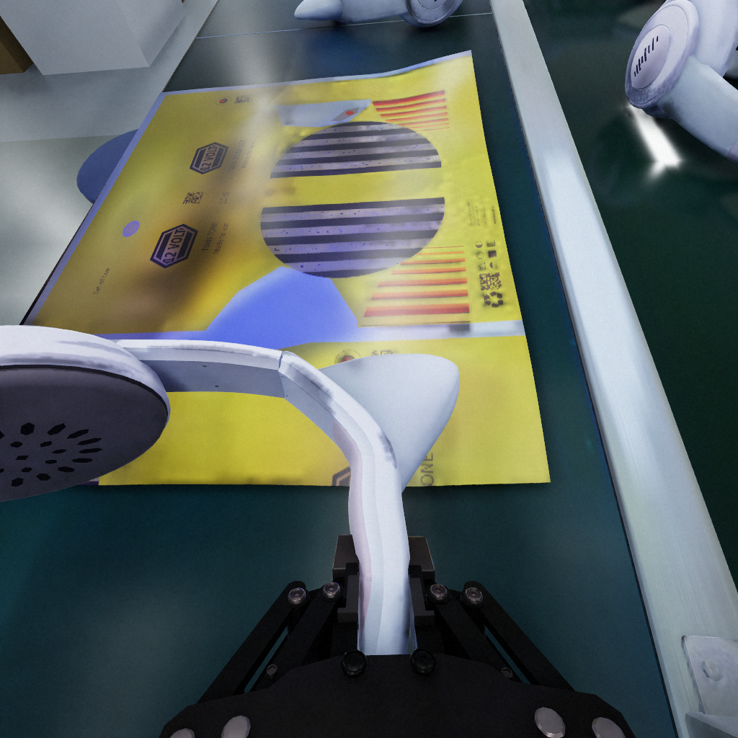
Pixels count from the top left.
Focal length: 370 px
measured depth of the white headphones seen at (x=90, y=392)	5 in.
the surface at (x=286, y=487) range from camera	8 in.
3D distance between the white headphones seen at (x=90, y=392) and the surface at (x=369, y=438)	4 in.
Euclidean distance the surface at (x=715, y=115) to the surface at (x=529, y=372)	11 in.
more distant of the surface at (x=529, y=372) / the surface at (x=499, y=39)	The surface at (x=499, y=39).
